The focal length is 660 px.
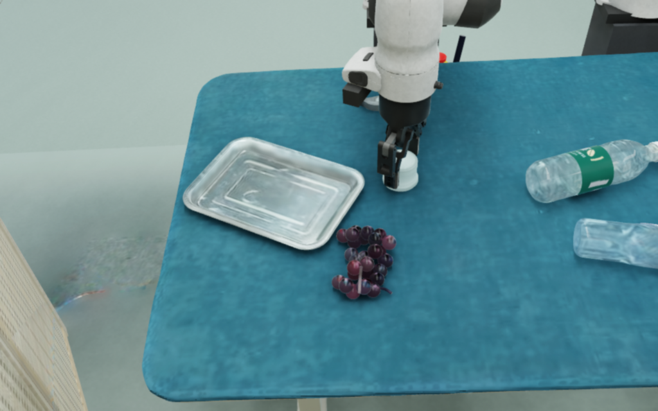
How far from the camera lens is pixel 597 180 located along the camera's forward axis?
3.253 ft

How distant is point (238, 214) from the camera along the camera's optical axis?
3.380 ft

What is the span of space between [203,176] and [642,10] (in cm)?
95.9

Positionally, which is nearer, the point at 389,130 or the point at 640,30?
the point at 389,130

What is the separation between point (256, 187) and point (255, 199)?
0.027m

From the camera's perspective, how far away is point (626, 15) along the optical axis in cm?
135.8

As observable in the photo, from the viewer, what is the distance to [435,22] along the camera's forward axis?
2.702 ft

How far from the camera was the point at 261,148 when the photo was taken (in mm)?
1125

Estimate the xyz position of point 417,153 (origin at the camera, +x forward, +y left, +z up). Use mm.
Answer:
(1066, -145, 85)

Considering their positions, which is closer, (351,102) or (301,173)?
(351,102)

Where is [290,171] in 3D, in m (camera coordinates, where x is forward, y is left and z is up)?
(1.095, 0.064, 0.057)

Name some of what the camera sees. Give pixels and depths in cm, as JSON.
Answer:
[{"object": "clear bottle", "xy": [622, 249], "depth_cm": 89.4}, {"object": "tray", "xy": [264, 183], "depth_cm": 107.8}]

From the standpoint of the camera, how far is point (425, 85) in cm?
88.4

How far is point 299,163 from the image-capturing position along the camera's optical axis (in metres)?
1.100

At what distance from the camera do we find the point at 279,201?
3.431 feet

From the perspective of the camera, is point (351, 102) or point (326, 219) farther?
point (326, 219)

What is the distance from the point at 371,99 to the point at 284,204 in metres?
0.292
